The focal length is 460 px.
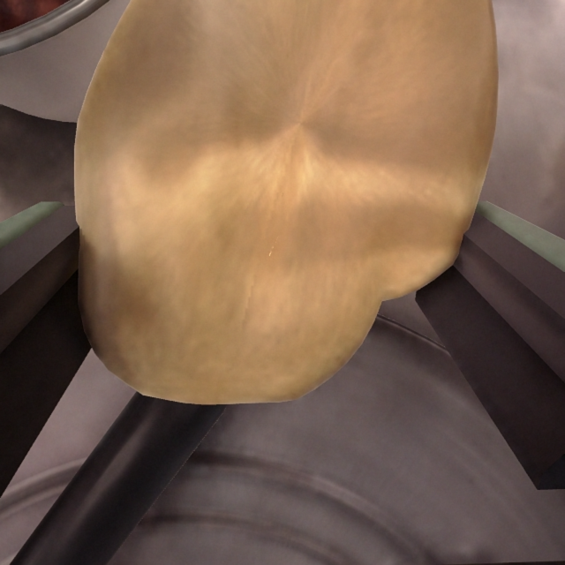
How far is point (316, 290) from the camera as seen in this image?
7.2 cm

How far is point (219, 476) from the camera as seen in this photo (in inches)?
6.50

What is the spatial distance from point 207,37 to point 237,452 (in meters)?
0.141

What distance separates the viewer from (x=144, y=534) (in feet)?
0.531

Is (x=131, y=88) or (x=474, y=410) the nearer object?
(x=131, y=88)

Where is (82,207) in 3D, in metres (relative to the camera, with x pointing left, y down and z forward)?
(0.033, -0.012, 0.075)

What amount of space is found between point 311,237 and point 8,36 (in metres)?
0.076

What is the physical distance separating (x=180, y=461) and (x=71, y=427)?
55mm

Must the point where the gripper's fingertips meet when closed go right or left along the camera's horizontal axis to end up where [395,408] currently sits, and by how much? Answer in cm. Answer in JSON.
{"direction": "right", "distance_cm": 4.5}

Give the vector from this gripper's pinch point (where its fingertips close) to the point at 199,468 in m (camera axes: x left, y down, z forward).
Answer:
(0.027, 0.076, 0.064)

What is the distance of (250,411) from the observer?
16.9 cm

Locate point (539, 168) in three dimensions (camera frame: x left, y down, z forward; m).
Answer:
(-0.111, -0.049, 0.196)

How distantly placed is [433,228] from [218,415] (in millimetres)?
98

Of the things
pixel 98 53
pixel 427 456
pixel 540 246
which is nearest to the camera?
pixel 540 246

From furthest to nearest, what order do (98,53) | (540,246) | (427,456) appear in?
(427,456), (98,53), (540,246)

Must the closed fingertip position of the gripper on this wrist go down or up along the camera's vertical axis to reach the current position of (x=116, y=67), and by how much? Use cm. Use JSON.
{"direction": "up", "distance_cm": 2.4}

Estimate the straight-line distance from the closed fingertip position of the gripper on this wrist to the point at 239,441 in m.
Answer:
0.097

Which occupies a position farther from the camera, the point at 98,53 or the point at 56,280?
the point at 98,53

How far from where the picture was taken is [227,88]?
7.2cm

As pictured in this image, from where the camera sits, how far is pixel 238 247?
0.076 m

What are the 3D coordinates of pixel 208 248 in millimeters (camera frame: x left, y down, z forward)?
(12, -6, 74)

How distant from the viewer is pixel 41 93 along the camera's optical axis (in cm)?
13.4

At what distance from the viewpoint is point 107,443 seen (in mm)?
132

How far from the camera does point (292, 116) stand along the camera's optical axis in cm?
7.6

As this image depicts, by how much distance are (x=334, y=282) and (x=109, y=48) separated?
5.0cm

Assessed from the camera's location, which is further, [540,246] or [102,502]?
[102,502]

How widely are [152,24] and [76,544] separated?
0.419 feet
